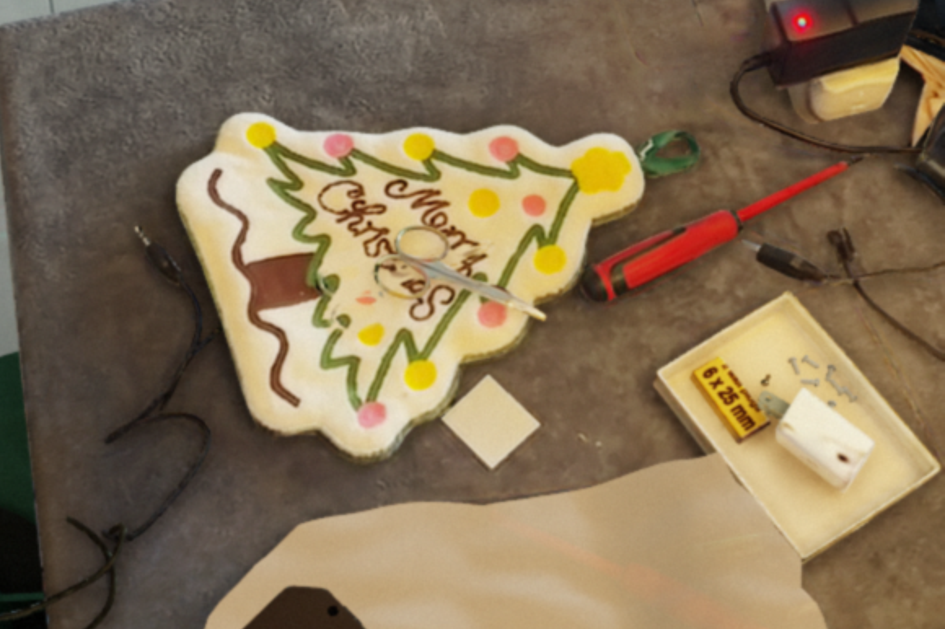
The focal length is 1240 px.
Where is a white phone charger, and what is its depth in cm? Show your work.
Position in the image: (844, 455)
Edge pixels: (762, 392), (860, 468)
Span in the image = √((860 − 762)² + (468 − 392)²) = 124 px
Physical span ≈ 5.5 cm
Distance from the camera = focal length × physical span / span in the image = 1240 × 5.5 / 124 = 55.0 cm
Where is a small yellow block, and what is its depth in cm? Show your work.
Position in the image: (732, 393)
Edge pixels: (703, 365), (755, 434)
Span in the image = √((755 − 703)² + (434 − 365)²) = 86 px
Physical span ≈ 4.2 cm
Distance from the camera = focal length × physical span / span in the image = 1240 × 4.2 / 86 = 60.6 cm
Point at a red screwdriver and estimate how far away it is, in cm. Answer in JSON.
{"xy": [631, 259], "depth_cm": 61.3}
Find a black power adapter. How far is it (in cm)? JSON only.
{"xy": [813, 46], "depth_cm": 59.9}
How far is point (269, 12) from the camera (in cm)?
70.1
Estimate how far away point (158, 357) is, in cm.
62.2
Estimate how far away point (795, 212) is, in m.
0.640
